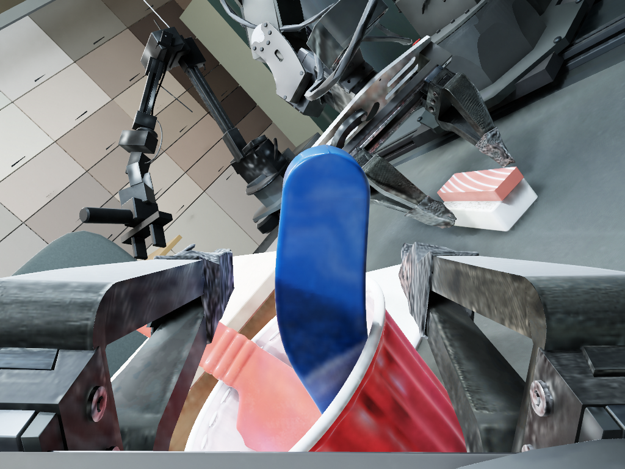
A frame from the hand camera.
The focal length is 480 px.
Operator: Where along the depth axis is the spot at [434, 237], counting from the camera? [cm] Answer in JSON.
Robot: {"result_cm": 42.4}
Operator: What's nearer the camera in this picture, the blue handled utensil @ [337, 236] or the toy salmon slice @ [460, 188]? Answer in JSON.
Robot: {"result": "blue handled utensil"}
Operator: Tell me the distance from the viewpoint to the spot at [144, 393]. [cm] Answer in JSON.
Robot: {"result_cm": 10.4}
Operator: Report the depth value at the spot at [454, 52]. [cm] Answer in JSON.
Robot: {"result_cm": 52.2}
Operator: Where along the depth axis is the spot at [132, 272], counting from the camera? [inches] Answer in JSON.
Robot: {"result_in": 3.6}
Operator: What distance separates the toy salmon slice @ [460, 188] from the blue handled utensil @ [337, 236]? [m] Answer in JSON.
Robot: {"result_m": 0.271}
